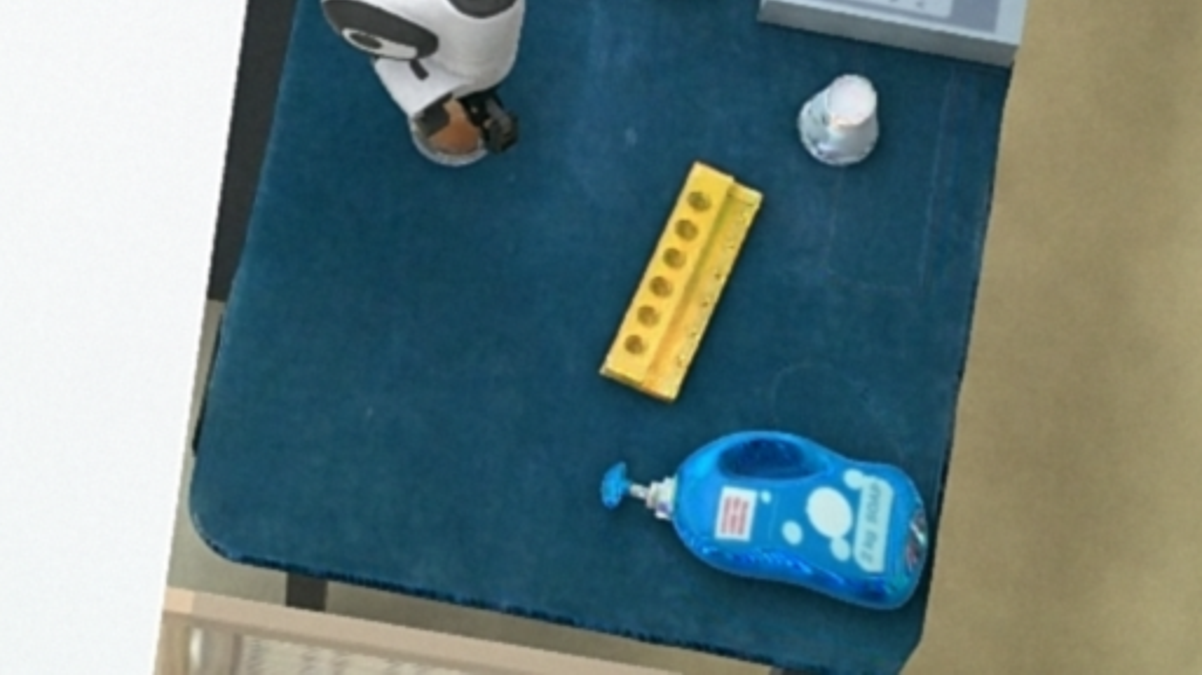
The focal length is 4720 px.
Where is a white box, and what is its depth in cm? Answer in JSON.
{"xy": [950, 17], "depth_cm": 455.6}
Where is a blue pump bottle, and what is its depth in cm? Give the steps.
Location: (711, 498)
Opposite edges: (611, 467), (927, 544)
Apparent span = sqrt((927 - 611)**2 + (544 - 467)**2) = 325 px
Actual span ~ 30.3 cm
Distance from the camera = focal length * actual span / apparent span = 4720 * 30.3 / 325 = 440.0 cm
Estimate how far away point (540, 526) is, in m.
4.438
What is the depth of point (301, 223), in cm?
452.2
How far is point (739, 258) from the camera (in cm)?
453.2
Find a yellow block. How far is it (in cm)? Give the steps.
Location: (687, 291)
Opposite edges: (636, 388), (730, 178)
Apparent span = sqrt((730 - 636)**2 + (388 - 178)**2) = 230 px
Actual span ~ 22.8 cm
Distance from the camera = focal length * actual span / apparent span = 4720 * 22.8 / 230 = 467.9 cm
